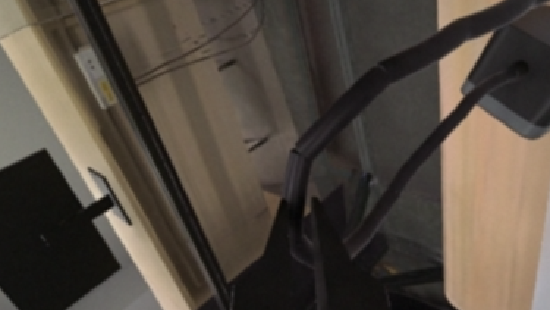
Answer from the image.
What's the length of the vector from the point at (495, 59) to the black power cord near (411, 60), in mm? Straight line: 173 mm.
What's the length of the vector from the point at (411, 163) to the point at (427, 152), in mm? Straight line: 11 mm.
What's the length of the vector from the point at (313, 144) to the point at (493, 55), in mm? Straight line: 194 mm.
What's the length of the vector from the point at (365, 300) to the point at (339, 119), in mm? Straight line: 45 mm.
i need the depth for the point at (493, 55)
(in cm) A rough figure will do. I'd say 23 cm.
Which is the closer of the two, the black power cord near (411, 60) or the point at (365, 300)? The nearer one is the point at (365, 300).
